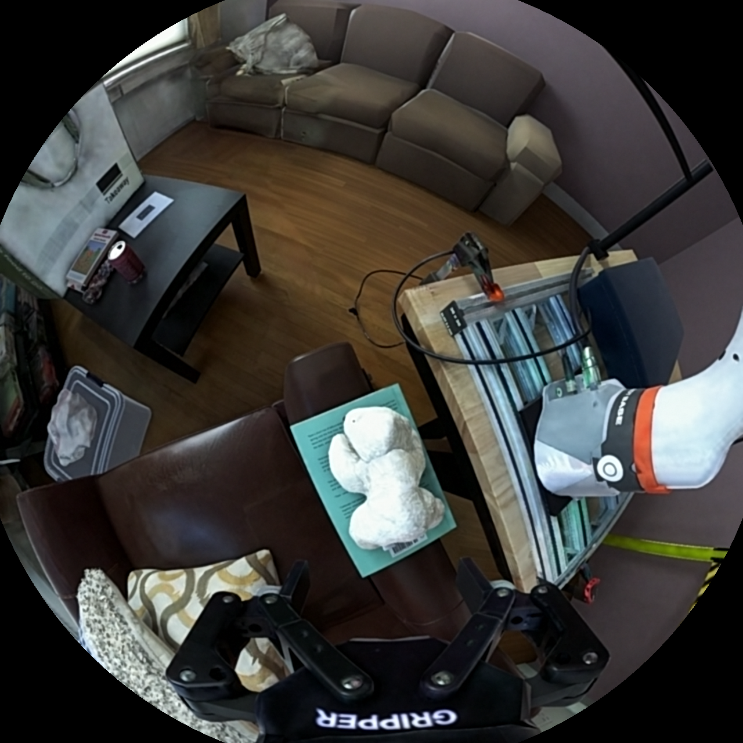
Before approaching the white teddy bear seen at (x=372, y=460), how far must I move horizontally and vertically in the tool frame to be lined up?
0.6 cm left, 4.3 cm up

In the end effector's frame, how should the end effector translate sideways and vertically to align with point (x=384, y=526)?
0.6 cm right, 2.8 cm down

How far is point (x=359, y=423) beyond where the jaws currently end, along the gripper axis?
~13.9 cm

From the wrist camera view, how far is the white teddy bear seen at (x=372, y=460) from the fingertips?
~13.7 cm

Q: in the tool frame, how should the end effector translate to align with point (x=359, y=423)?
2.0 cm left, 8.0 cm up

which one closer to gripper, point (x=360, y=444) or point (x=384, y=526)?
point (x=384, y=526)

